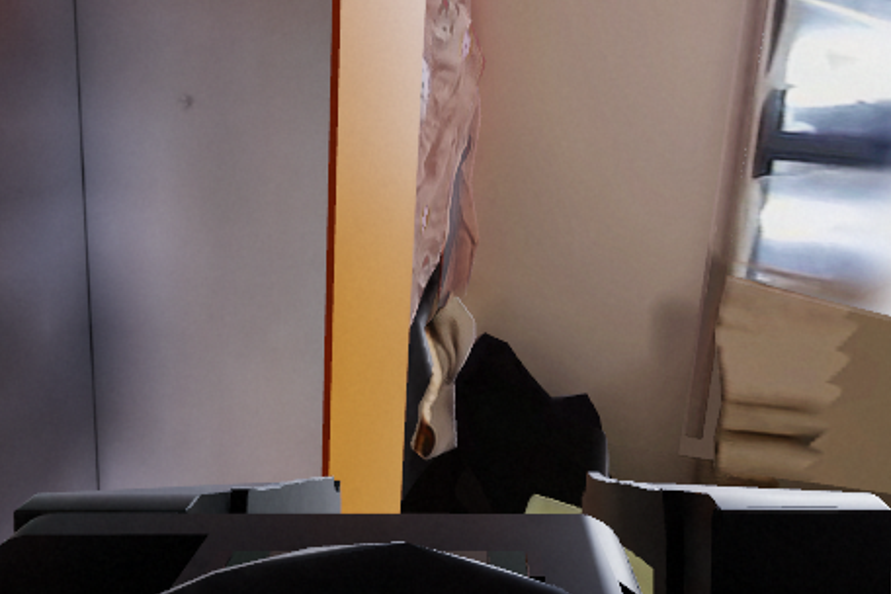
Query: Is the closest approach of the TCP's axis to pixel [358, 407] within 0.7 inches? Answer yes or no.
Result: No
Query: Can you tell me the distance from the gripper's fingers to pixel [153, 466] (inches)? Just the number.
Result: 7
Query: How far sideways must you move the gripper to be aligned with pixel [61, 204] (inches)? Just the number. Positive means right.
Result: -6
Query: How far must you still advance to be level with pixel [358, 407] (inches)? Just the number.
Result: 2
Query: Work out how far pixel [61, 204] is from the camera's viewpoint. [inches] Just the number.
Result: 11
